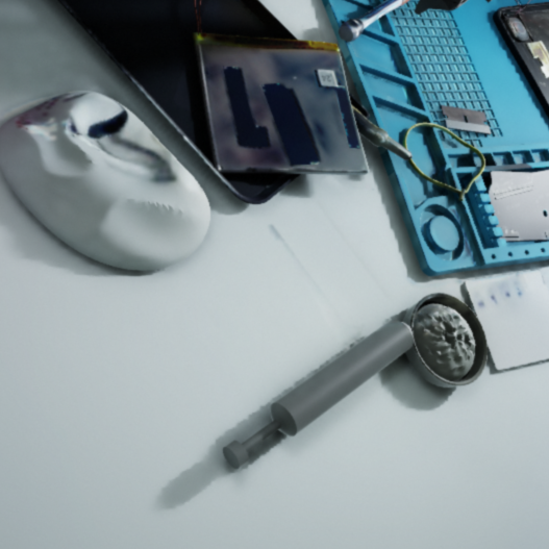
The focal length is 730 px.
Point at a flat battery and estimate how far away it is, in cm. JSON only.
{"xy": [267, 98], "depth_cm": 43.8}
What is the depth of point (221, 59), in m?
0.440
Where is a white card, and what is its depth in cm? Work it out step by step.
Pixel: (524, 314)
Opposite edges: (502, 275), (533, 362)
Apparent size = sqrt((533 - 502)**2 + (362 - 275)**2) = 92 px
Real size ~ 5.7 cm
Depth = focal length * real size / apparent size = 730 * 5.7 / 92 = 45.2 cm
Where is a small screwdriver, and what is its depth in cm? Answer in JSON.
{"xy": [395, 1], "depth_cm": 51.3}
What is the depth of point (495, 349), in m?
0.445
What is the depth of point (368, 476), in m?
0.384
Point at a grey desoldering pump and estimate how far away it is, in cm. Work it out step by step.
Pixel: (290, 406)
Opposite edges: (307, 378), (329, 409)
Apparent size = sqrt((329 - 307)**2 + (409 - 378)**2) = 38 px
Real size ~ 1.9 cm
Depth = focal length * real size / apparent size = 730 * 1.9 / 38 = 36.5 cm
